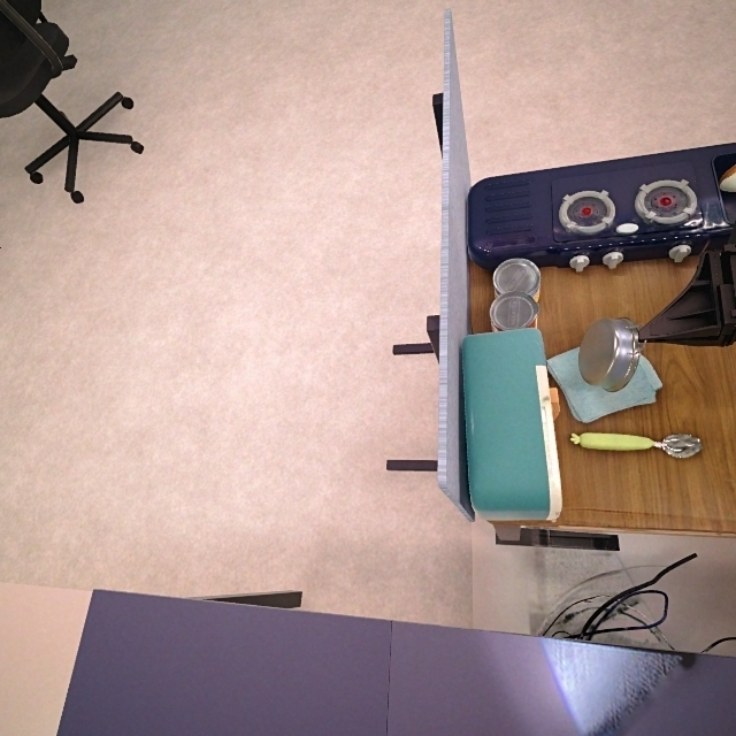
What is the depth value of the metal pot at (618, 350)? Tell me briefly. Close to 2.0 ft.
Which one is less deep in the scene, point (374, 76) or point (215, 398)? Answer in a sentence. Point (215, 398) sits closer.
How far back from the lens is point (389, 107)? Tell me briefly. Somewhere near 6.6 ft.
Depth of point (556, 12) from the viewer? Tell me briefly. About 6.4 ft from the camera.
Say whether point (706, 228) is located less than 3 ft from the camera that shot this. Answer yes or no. Yes.
